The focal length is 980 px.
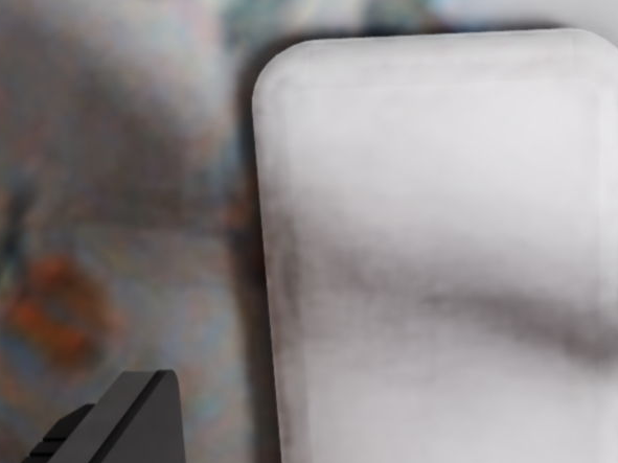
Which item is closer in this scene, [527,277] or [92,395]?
[527,277]

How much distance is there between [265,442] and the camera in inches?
8.09

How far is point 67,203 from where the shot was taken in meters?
0.198

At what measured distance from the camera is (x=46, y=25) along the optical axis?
7.46 inches

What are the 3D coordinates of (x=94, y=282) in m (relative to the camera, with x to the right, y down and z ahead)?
(-0.042, 0.010, 0.202)

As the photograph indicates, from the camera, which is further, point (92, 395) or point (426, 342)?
point (92, 395)

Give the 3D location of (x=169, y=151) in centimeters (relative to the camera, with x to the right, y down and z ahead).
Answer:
(-2.6, -1.6, 19.2)

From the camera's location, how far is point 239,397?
204mm

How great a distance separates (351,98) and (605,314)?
2.26 inches

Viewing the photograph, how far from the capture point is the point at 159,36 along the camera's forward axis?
18.7 centimetres

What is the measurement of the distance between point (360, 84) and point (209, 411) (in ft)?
0.261

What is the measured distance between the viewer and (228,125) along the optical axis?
0.189 metres

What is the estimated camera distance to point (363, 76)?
0.162 meters

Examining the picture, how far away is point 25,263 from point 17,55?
0.134ft

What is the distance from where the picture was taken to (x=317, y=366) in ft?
0.581

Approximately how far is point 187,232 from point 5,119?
0.132ft
